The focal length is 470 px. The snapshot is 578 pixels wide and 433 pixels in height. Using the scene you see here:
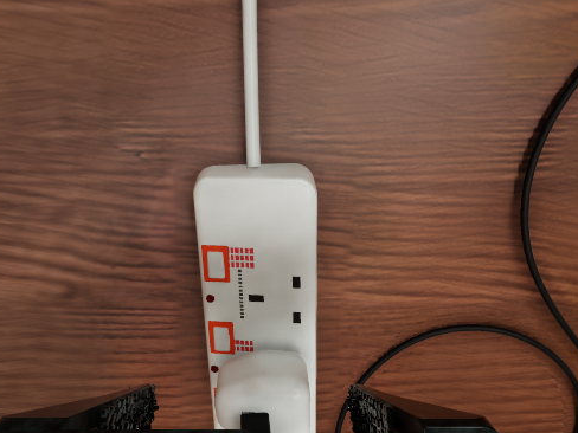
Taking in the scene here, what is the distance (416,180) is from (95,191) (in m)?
0.181

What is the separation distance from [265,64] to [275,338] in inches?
5.86

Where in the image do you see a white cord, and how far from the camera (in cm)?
(250, 123), 23.7 cm

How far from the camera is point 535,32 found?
0.794 feet

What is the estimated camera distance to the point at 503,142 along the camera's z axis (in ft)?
0.856

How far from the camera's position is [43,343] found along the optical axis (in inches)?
11.42

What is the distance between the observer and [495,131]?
0.849 feet

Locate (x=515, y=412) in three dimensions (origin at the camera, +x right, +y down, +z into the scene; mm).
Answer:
(155, 134, 327)

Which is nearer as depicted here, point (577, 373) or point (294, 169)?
point (294, 169)

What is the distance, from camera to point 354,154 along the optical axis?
0.259m

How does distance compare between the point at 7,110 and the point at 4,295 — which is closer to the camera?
the point at 7,110

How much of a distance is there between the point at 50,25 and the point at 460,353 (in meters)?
0.305

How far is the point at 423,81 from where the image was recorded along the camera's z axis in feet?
0.811

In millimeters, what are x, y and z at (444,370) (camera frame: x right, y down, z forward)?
(102, 102, 312)

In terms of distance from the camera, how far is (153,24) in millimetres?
230

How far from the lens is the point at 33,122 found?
0.243 meters

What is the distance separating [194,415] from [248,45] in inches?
9.48

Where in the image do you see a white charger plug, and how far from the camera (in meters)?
(274,383), 0.234 meters

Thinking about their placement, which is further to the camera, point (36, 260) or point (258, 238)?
point (36, 260)
